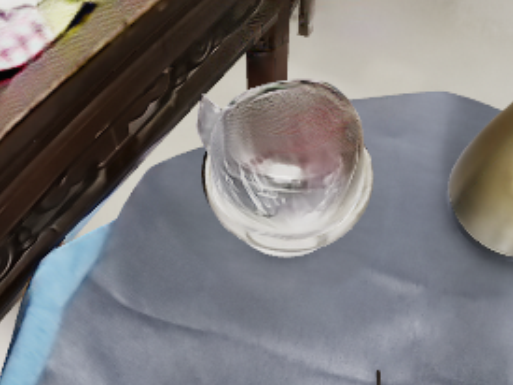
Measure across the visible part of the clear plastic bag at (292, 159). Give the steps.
Actual span ≈ 15.5 cm
Endpoints: (211, 175), (363, 146)
Apparent span = √((363 - 211)² + (175 - 146)²) = 155 px
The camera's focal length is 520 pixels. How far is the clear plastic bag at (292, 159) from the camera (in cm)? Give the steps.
Depth = focal length × actual span / apparent span = 520 × 15.5 / 155 = 52.0 cm
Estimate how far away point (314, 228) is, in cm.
50.8
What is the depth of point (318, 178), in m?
0.47
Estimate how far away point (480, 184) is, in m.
0.53
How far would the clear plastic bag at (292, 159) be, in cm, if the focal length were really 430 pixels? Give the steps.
Depth = focal length × actual span / apparent span = 430 × 15.5 / 155 = 43.0 cm
